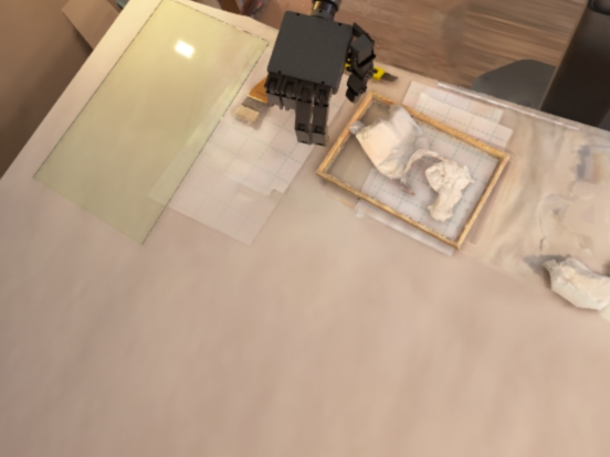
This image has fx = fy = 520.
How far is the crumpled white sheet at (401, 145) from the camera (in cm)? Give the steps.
True size ≈ 11.8 cm
Endpoints: (374, 165), (421, 131)
Size in pixels = √((421 - 374)² + (165 - 131)²) = 58 px
Distance from the camera = focal length × true size / size in pixels = 520 × 11.8 / 58 = 105.8 cm
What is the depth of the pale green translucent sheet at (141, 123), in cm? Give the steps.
True size ≈ 51.8 cm
Endpoints: (86, 211), (209, 16)
Size in pixels = √((209 - 86)² + (211 - 16)²) = 231 px
Distance from the camera = focal length × true size / size in pixels = 520 × 51.8 / 231 = 116.6 cm
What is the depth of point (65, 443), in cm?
90.2
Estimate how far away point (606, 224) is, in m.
0.949
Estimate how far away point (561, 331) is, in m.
0.889
